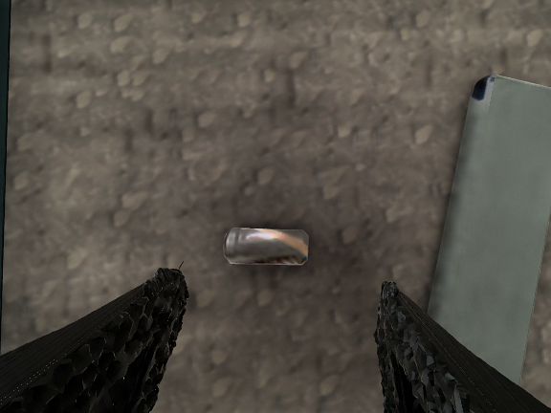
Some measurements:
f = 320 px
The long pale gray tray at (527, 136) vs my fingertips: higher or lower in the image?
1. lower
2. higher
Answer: 2
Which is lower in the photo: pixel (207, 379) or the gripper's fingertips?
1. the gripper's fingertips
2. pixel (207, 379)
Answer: 2
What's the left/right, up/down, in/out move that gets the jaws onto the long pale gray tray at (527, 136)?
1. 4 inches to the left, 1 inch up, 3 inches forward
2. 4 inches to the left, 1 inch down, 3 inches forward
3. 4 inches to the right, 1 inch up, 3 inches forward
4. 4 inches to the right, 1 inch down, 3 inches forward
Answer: 3
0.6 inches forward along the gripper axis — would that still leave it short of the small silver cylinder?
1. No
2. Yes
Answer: 2
